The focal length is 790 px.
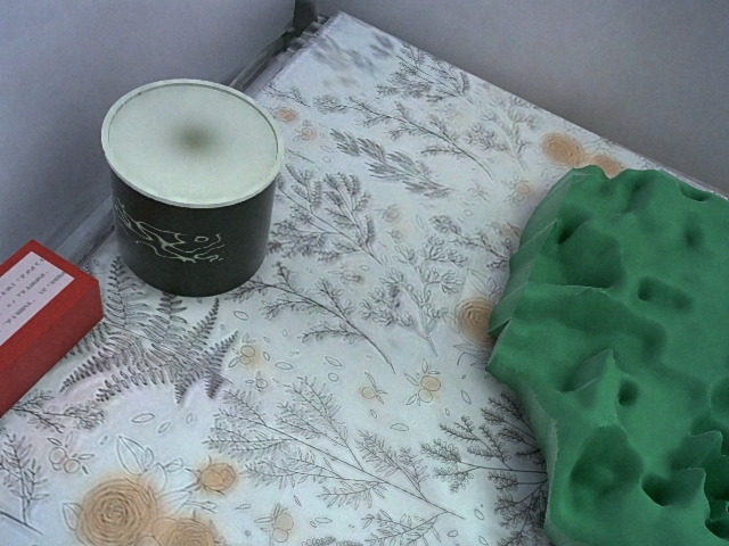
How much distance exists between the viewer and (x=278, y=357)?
0.504 m

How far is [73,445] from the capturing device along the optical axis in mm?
446

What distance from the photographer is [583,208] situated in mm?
533

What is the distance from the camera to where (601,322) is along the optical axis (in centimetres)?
48.9

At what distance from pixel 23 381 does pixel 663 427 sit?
1.181 ft

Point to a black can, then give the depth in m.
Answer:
(165, 239), 0.469 m

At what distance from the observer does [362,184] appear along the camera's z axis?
60.6 cm

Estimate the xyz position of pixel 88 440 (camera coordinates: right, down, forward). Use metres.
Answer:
(-0.157, 0.096, 0.450)

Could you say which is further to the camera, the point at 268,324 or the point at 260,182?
the point at 268,324

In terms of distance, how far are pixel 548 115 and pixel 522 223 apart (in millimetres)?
137

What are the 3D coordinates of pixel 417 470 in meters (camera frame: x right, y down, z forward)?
(0.032, 0.119, 0.476)

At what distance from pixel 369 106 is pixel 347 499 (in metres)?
0.339

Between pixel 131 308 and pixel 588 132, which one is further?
pixel 588 132

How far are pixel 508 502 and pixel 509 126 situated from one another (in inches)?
13.19

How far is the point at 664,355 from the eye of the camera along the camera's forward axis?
0.462m

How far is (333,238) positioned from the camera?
1.869ft

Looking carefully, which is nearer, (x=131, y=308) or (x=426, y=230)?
(x=131, y=308)

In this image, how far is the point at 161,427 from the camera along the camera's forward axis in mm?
462
